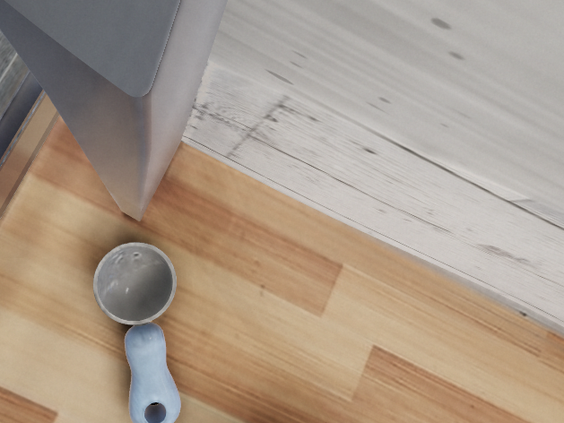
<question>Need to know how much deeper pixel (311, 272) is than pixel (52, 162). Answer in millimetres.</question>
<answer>33</answer>
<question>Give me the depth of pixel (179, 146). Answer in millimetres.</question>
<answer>226</answer>
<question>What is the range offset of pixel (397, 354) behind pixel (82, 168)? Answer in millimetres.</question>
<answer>39</answer>
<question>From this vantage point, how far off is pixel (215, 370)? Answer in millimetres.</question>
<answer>225</answer>
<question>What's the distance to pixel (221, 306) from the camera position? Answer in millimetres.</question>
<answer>227</answer>
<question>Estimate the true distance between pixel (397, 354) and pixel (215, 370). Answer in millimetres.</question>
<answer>95</answer>
